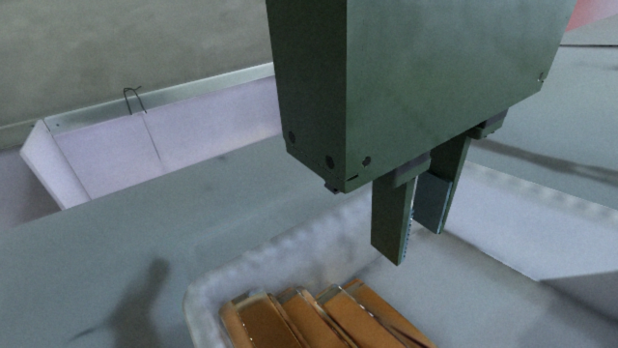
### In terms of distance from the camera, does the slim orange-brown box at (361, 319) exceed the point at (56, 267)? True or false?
False.

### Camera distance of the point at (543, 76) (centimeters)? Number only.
16.7

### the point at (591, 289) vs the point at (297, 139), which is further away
point at (591, 289)

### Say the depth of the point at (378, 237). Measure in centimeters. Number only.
19.4

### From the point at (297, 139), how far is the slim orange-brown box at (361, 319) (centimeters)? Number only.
17.8

